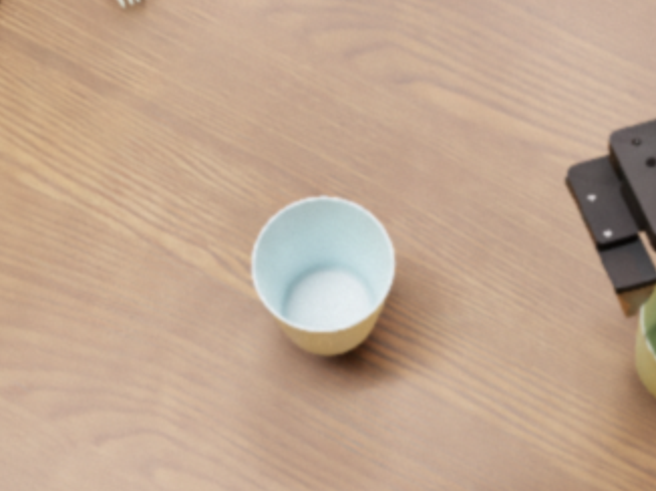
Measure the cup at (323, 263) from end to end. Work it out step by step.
Real span ≈ 8.1 cm
Edge pixels: (287, 336), (354, 203)
Apparent span = √((354 - 287)² + (336 - 203)²) = 149 px
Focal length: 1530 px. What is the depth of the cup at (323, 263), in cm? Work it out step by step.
Depth = focal length · real span / apparent span = 1530 · 8.1 / 149 = 83.2 cm
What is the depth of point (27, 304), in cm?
90.2
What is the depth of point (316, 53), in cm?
93.8
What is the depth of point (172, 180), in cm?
92.0
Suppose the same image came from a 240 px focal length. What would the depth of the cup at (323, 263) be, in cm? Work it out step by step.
Depth = focal length · real span / apparent span = 240 · 8.1 / 149 = 13.0 cm
